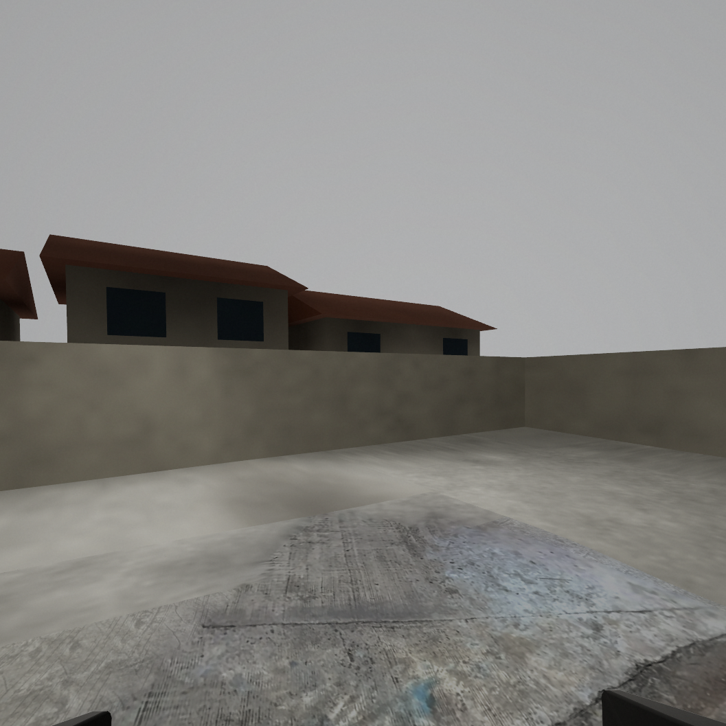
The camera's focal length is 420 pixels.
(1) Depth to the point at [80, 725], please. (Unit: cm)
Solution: 5.7 centimetres
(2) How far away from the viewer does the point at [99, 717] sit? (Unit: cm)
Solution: 6.1 centimetres
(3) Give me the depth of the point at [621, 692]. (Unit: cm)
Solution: 6.1 centimetres
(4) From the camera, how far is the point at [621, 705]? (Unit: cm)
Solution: 5.8 centimetres
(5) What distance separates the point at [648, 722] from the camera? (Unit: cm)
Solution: 5.2 centimetres
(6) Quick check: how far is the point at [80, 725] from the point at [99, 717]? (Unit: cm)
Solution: 0.5 centimetres
